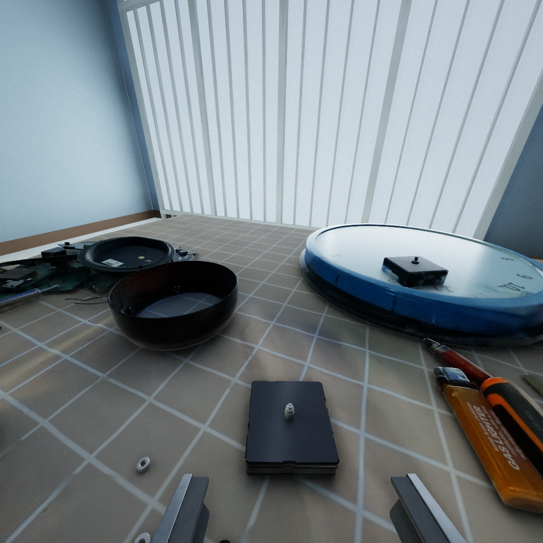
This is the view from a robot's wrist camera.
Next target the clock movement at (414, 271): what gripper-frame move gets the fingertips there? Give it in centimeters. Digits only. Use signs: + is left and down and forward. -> [-14.9, -9.5, 14.3]
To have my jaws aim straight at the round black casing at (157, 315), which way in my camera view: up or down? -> up
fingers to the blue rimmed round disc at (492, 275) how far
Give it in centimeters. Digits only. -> 34.3
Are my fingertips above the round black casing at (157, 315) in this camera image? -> no
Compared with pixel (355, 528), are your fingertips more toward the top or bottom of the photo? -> top
